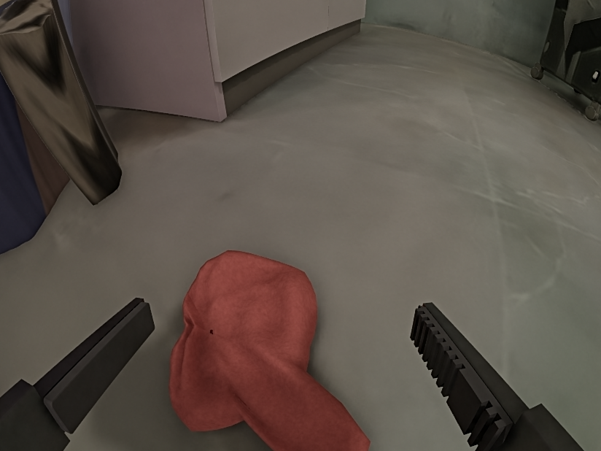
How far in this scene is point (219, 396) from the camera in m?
0.14

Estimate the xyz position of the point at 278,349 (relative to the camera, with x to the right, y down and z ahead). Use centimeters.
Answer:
(-1.3, 7.7, 16.1)

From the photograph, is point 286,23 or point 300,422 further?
point 286,23

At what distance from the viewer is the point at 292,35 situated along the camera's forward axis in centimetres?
46.6

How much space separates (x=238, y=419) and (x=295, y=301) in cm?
8.7

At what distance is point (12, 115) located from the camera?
0.613ft

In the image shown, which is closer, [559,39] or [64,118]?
[64,118]

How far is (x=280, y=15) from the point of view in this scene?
0.40 metres

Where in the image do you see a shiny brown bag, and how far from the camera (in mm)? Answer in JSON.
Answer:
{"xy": [36, 88], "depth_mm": 165}

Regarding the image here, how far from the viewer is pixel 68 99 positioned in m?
0.20

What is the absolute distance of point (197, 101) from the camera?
1.271 feet

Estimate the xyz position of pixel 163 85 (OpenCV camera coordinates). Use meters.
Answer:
(-0.234, -0.234, 0.389)

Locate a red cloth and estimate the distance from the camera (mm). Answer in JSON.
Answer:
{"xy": [263, 323], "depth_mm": 179}

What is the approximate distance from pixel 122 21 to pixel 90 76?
0.749 feet

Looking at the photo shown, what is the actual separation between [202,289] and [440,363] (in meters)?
0.17

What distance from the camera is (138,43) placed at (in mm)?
338

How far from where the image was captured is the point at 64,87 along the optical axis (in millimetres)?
194

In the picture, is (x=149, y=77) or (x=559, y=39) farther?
(x=559, y=39)

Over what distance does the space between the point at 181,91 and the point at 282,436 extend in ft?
1.51
